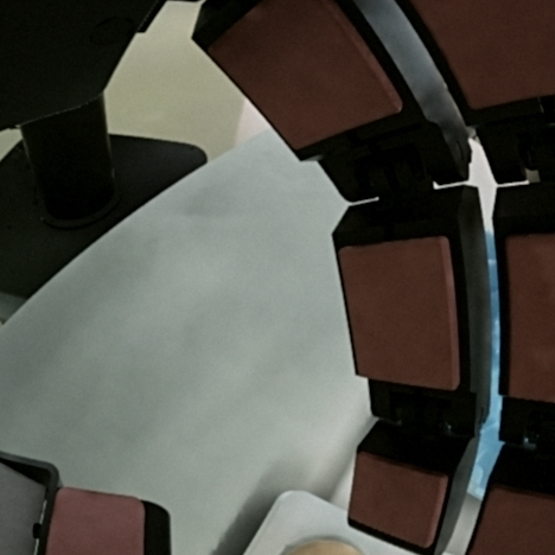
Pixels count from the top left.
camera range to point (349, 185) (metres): 0.073
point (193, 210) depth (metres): 0.248
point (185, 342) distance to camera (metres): 0.188
